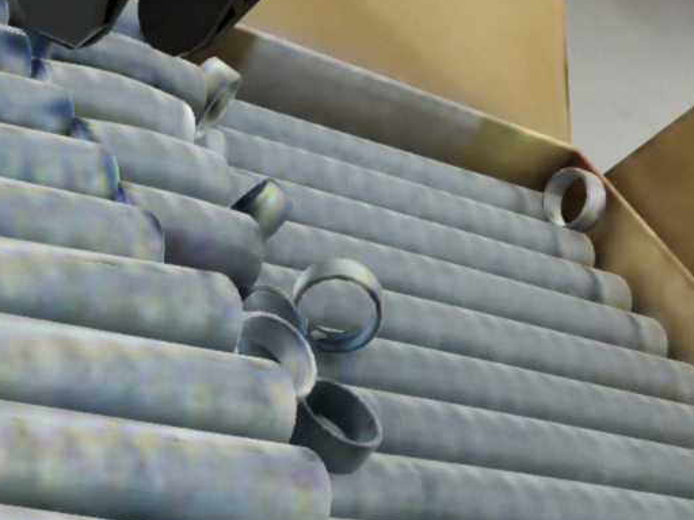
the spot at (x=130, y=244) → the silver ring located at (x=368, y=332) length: 6 centimeters
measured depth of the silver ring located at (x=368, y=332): 32 centimeters
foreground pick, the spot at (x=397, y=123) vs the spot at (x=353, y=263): The spot at (x=353, y=263)
